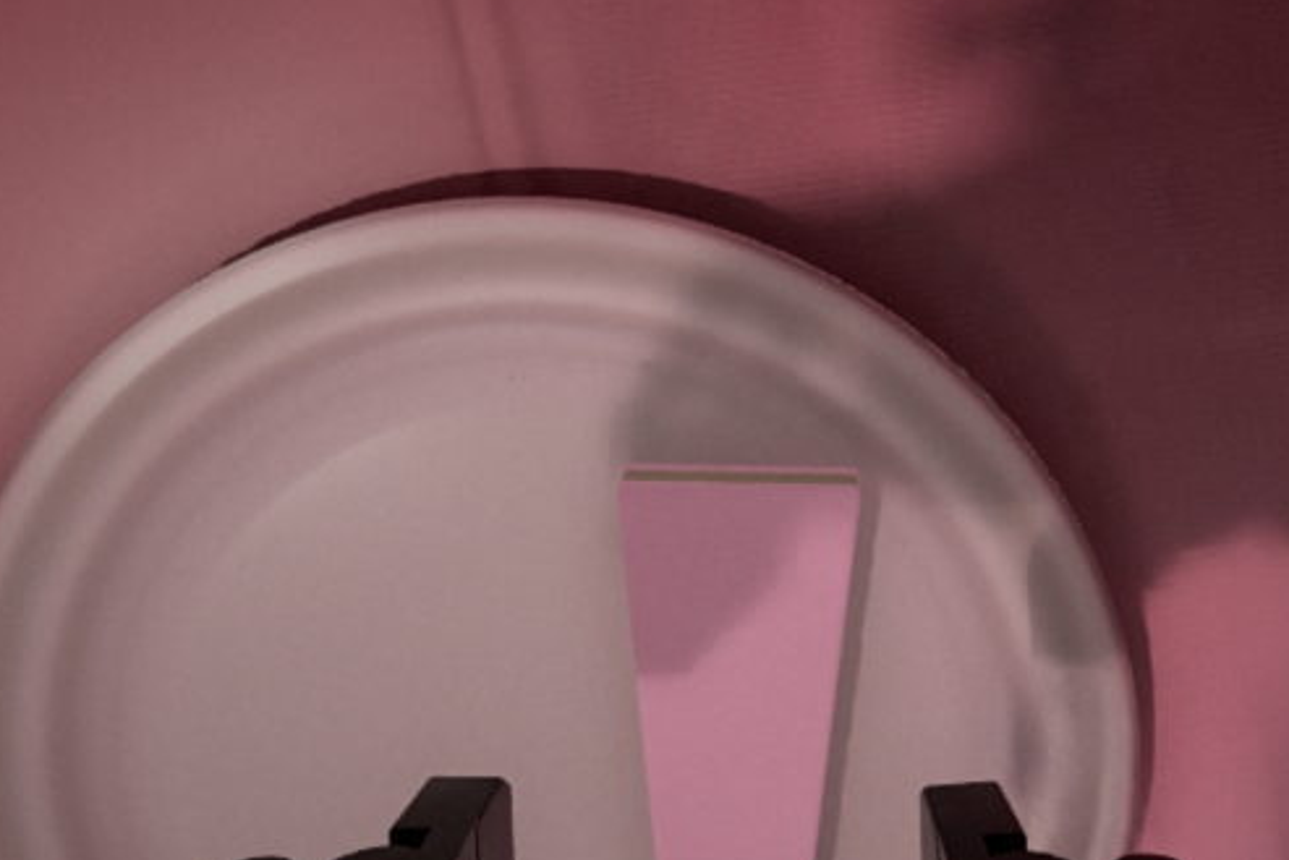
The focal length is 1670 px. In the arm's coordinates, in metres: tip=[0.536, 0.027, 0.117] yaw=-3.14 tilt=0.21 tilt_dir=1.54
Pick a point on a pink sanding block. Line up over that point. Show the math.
Pink sanding block: at (767, 641)
Spot straight below the gripper: (729, 693)
Gap right in the picture ~ 0.004 m
Gap up in the picture ~ 0.007 m
Picture right, in the arm's axes = (cos(yaw), sin(yaw)) = (cos(-3.14), sin(-3.14)) = (-1.000, -0.002)
Picture up, in the arm's axes = (-sin(yaw), cos(yaw)) = (0.002, -1.000)
Move = gap right * picture right + gap up * picture up = 0.004 * (-1.000, -0.002) + 0.007 * (0.002, -1.000) = (-0.004, -0.007) m
New position = tip + move = (0.536, 0.027) + (-0.004, -0.007) = (0.532, 0.020) m
Distance to move = sqrt((-0.004)**2 + (-0.007)**2) = 0.008 m
Lined up already (within 0.02 m)? 0.008 < 0.02, so yes
